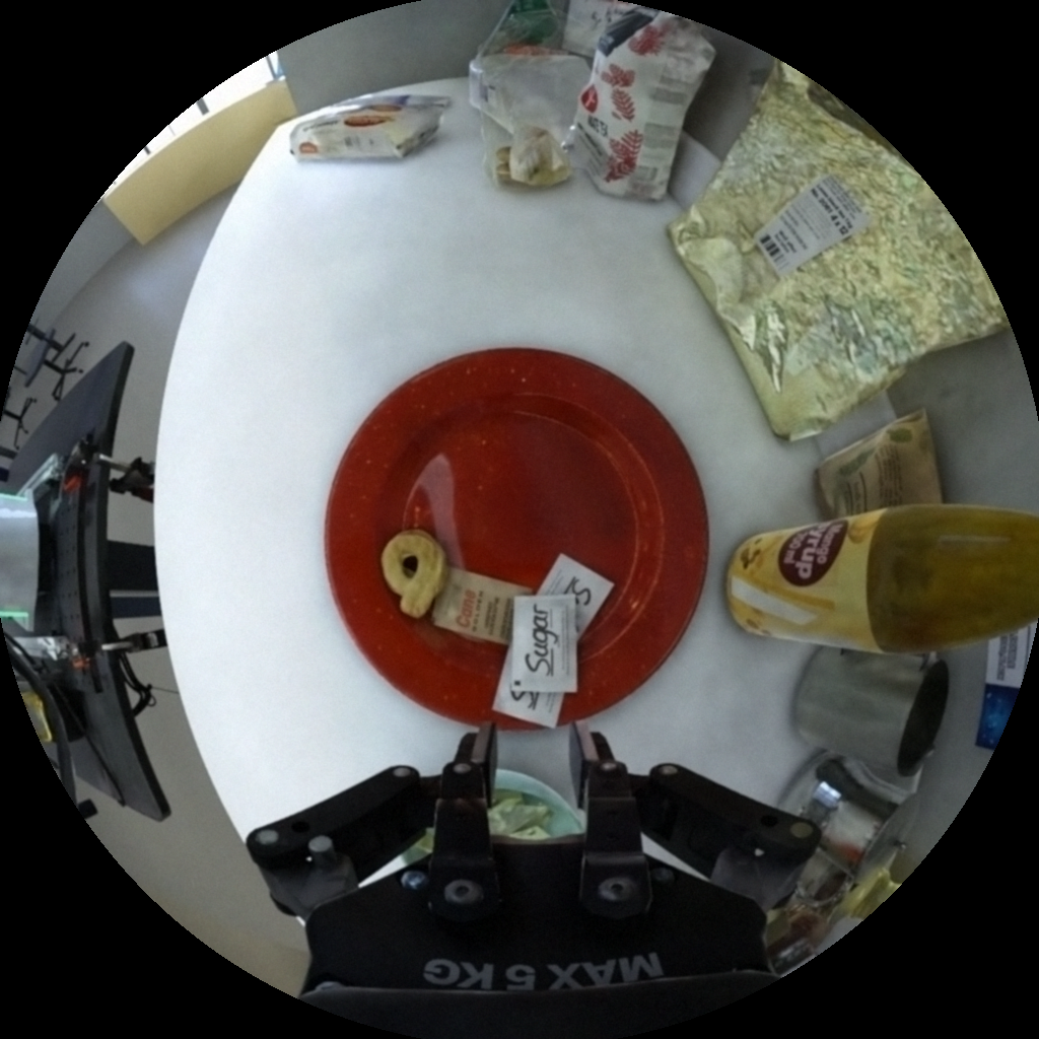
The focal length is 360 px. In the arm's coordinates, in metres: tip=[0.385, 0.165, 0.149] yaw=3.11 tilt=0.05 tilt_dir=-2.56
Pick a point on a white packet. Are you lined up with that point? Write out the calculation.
White packet: at (540, 633)
Where the gripper would land: (522, 690)
Gap right in the picture ≈ 0.011 m
Gap up in the picture ≈ 0.036 m
Picture right, in the arm's axes = (cos(yaw), sin(yaw)) = (cos(3.11), sin(3.11)) = (-1.000, 0.032)
Picture up, in the arm's axes = (-sin(yaw), cos(yaw)) = (-0.032, -1.000)
Move = gap right × picture right + gap up × picture up = 0.011 × (-1.000, 0.032) + 0.036 × (-0.032, -1.000) = (-0.012, -0.036) m
Goal = tip + move = (0.385, 0.165) + (-0.012, -0.036) = (0.373, 0.129) m
Length of the move = √((-0.012)² + (-0.036)²) = 0.038 m
Lined up (within 0.02 m)? 0.038 ≥ 0.02, so no
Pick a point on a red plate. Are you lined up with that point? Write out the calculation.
Red plate: at (579, 451)
Where the gripper would land: (522, 690)
Gap right in the picture ≈ 0.042 m
Gap up in the picture ≈ 0.159 m
Picture right, in the arm's axes = (cos(yaw), sin(yaw)) = (cos(3.11), sin(3.11)) = (-1.000, 0.032)
Picture up, in the arm's axes = (-sin(yaw), cos(yaw)) = (-0.032, -1.000)
Move = gap right × picture right + gap up × picture up = 0.042 × (-1.000, 0.032) + 0.159 × (-0.032, -1.000) = (-0.047, -0.158) m
Goal = tip + move = (0.385, 0.165) + (-0.047, -0.158) = (0.338, 0.007) m
Length of the move = √((-0.047)² + (-0.158)²) = 0.165 m
Lined up (within 0.02 m)? 0.165 ≥ 0.02, so no
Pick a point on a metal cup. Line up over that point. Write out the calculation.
Metal cup: at (844, 704)
Where the gripper would land: (522, 690)
Gap right in the picture ≈ 0.245 m
Gap up in the picture ≈ -0.040 m
Picture right, in the arm's axes = (cos(yaw), sin(yaw)) = (cos(3.11), sin(3.11)) = (-1.000, 0.032)
Picture up, in the arm's axes = (-sin(yaw), cos(yaw)) = (-0.032, -1.000)
Move = gap right × picture right + gap up × picture up = 0.245 × (-1.000, 0.032) + (-0.040) × (-0.032, -1.000) = (-0.244, 0.048) m
Goal = tip + move = (0.385, 0.165) + (-0.244, 0.048) = (0.141, 0.213) m
Length of the move = √((-0.244)² + 0.048²) = 0.249 m
Lined up before the move (within 0.02 m)? 0.249 ≥ 0.02, so no
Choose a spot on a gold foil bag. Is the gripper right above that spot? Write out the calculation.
Gold foil bag: at (771, 239)
Where the gripper would land: (522, 690)
Gap right in the picture ≈ 0.214 m
Gap up in the picture ≈ 0.343 m
Picture right, in the arm's axes = (cos(yaw), sin(yaw)) = (cos(3.11), sin(3.11)) = (-1.000, 0.032)
Picture up, in the arm's axes = (-sin(yaw), cos(yaw)) = (-0.032, -1.000)
Move = gap right × picture right + gap up × picture up = 0.214 × (-1.000, 0.032) + 0.343 × (-0.032, -1.000) = (-0.225, -0.336) m
Goal = tip + move = (0.385, 0.165) + (-0.225, -0.336) = (0.160, -0.171) m
Length of the move = √((-0.225)² + (-0.336)²) = 0.404 m
Lined up (within 0.02 m)? 0.404 ≥ 0.02, so no
